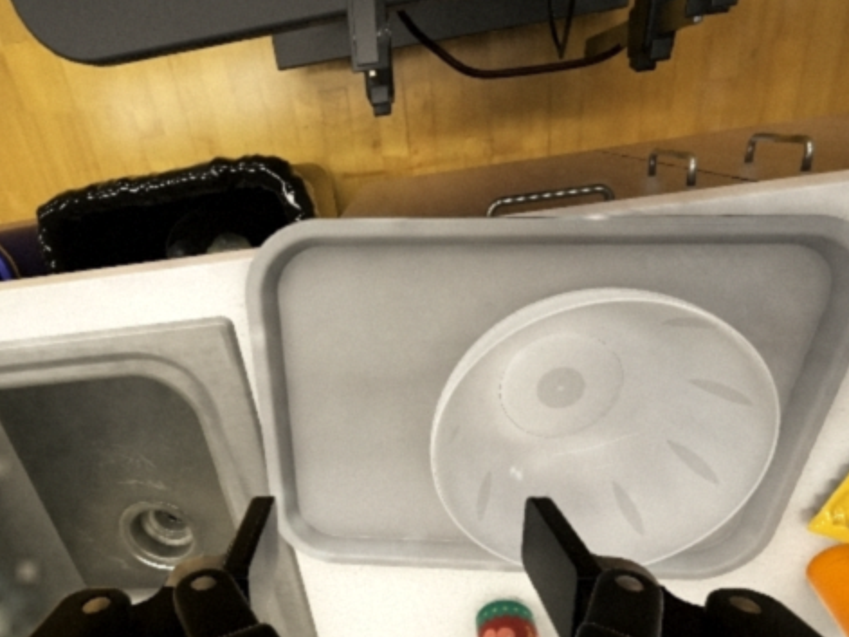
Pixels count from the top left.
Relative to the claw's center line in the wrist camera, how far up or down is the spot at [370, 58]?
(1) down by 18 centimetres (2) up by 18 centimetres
2
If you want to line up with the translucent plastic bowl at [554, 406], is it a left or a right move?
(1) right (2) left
1
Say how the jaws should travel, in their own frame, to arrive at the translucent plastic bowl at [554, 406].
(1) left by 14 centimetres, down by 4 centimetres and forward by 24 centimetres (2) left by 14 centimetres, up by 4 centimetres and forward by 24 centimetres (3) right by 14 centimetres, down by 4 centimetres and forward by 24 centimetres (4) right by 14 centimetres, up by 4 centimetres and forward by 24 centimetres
3
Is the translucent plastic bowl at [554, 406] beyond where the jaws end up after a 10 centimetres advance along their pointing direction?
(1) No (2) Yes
2
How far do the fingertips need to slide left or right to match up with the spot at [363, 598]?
left by 1 centimetre
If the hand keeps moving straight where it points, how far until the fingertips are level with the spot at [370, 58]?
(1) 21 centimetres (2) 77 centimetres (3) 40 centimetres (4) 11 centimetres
1
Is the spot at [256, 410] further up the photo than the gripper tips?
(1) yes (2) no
1
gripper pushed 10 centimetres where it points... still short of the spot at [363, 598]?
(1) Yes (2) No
1
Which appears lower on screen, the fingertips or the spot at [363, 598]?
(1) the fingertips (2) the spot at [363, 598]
2
